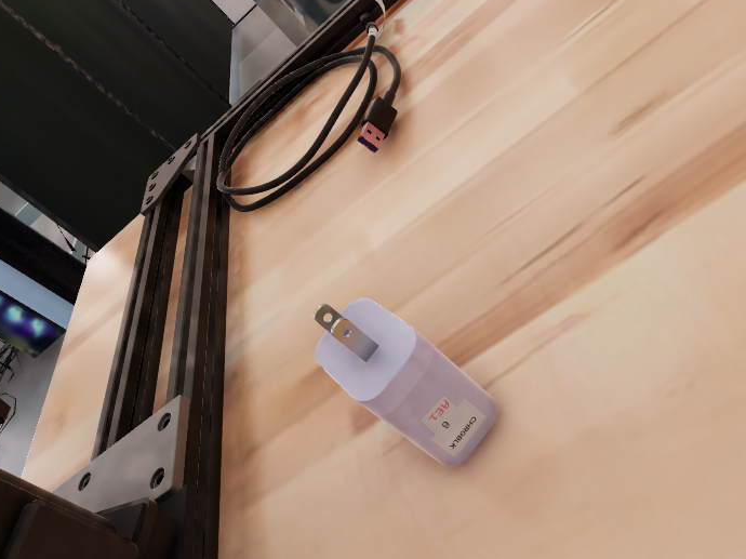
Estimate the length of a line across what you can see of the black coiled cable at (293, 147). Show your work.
Physical size ≈ 14.5 cm
Opposite edges: (235, 209), (388, 49)
Size in the image = √((388 - 235)² + (209 - 49)²) = 221 px
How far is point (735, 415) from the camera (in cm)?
16.6
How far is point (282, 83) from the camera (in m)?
0.510
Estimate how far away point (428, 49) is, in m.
0.410
